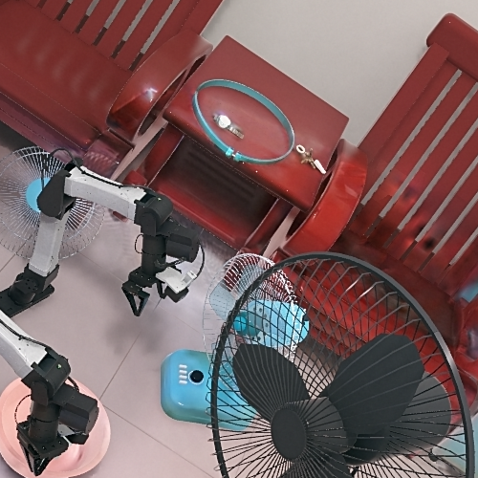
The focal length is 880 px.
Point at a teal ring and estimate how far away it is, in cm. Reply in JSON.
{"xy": [219, 143], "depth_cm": 239.3}
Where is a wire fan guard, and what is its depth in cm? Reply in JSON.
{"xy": [30, 198], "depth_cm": 239.9}
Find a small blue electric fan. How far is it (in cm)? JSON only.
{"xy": [179, 365], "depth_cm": 233.4}
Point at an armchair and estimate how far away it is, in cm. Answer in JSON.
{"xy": [46, 103], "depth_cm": 239.4}
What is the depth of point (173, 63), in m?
2.370
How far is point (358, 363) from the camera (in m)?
1.029
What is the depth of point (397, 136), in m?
2.697
